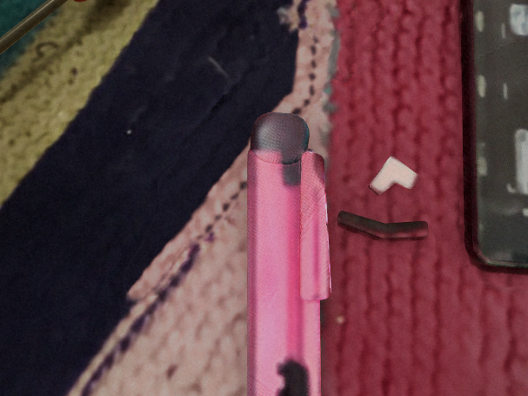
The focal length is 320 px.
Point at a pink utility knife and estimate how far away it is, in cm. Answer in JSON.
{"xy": [273, 260], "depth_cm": 7.3}
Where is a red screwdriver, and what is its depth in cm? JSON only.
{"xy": [32, 20], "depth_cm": 10.0}
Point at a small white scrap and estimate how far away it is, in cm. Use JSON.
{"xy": [409, 177], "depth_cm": 10.0}
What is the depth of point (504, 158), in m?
0.100
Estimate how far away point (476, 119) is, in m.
0.101
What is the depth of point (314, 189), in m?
0.073
